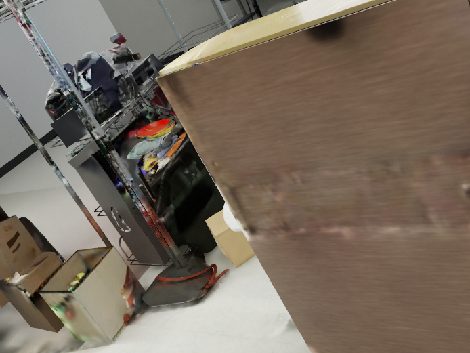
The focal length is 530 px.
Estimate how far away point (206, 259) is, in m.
2.372
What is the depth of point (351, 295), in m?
1.207
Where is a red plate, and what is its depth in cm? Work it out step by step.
Position in the image: (161, 125)
Endpoints: (136, 134), (174, 121)
Apparent size = √((174 - 136)² + (134 - 121)²) = 40 px
Physical size ≈ 16.4 cm
Distance from the camera = focal length × physical size / apparent size = 530 × 16.4 / 40 = 217.3 cm
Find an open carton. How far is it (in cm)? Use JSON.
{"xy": [84, 309], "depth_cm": 209.0}
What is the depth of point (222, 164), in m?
1.167
